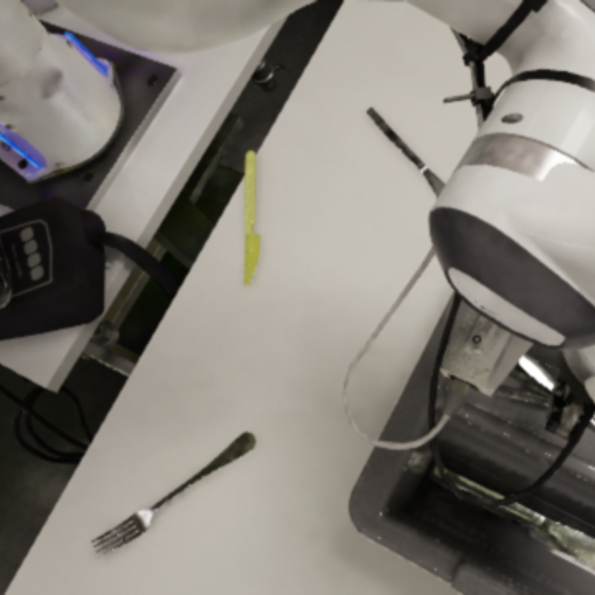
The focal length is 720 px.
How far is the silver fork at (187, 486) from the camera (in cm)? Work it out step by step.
True size ≈ 20.4 cm
Endpoints: (97, 551), (256, 438)
Apparent size = √((256 - 97)² + (551 - 438)²) = 195 px
Distance from the camera = focal length × true size / apparent size = 720 × 20.4 / 195 = 75.3 cm
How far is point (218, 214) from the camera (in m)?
1.492
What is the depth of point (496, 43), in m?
0.398
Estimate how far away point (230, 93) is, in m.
0.953
